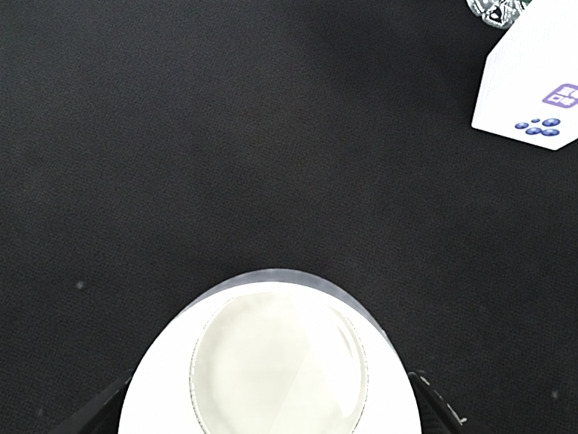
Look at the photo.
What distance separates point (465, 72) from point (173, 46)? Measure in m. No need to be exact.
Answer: 0.20 m
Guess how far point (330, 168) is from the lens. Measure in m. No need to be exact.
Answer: 0.22 m
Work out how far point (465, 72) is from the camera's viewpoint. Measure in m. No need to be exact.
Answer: 0.24 m
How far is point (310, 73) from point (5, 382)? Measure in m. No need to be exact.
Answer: 0.25 m
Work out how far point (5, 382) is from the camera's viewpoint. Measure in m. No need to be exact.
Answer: 0.20 m
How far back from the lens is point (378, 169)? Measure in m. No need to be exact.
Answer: 0.22 m
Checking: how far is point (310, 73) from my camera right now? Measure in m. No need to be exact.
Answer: 0.24 m
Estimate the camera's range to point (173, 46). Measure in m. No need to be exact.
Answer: 0.24 m
